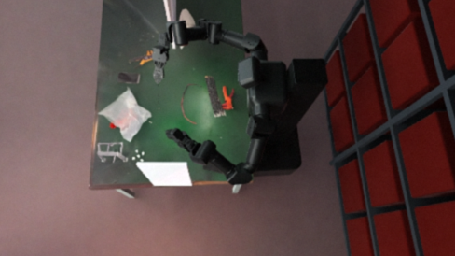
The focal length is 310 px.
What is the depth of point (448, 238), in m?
1.500
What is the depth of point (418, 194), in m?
1.706
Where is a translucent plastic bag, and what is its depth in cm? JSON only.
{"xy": [125, 119], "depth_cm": 192.0}
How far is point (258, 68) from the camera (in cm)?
155.9
